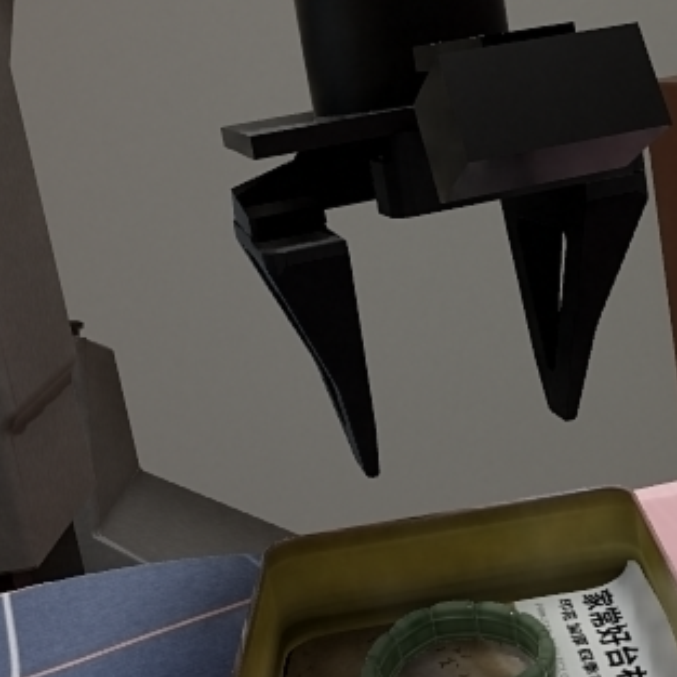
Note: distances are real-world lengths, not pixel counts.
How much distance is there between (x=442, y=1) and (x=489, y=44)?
6.4cm

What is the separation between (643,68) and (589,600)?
291 millimetres

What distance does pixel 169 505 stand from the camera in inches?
48.38

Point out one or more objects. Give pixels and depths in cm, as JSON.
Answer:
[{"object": "pink tin box", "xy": [535, 528], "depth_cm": 44.6}]

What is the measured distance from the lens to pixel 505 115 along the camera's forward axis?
19.6 centimetres

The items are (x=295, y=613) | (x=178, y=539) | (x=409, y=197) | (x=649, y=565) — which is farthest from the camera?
(x=178, y=539)

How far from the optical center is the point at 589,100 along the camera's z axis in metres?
0.199

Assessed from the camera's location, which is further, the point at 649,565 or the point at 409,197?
the point at 649,565

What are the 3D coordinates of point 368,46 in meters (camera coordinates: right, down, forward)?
(0.008, -0.073, 0.265)

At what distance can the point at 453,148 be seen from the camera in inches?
7.88

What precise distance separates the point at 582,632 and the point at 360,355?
0.198 meters

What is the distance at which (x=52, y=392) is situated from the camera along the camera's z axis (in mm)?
954

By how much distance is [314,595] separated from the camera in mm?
458

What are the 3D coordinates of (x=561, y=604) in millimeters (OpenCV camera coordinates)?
(91, 107, 444)

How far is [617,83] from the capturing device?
0.200 metres

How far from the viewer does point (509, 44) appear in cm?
19.9

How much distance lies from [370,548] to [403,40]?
0.811 ft
